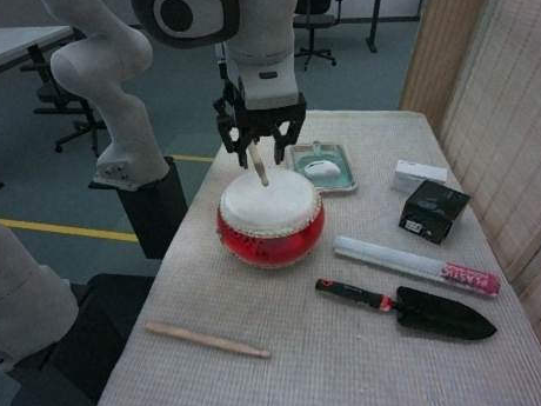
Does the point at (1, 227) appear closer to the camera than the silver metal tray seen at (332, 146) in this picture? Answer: yep
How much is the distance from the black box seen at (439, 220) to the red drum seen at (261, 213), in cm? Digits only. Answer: 38.2
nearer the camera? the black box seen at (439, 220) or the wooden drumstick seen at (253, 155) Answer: wooden drumstick
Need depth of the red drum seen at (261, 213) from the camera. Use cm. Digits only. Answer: 63.7
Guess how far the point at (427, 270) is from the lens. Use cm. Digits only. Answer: 63.9
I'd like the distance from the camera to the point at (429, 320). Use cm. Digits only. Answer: 58.9
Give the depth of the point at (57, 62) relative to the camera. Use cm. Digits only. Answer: 68.0
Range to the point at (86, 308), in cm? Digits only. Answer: 64.8
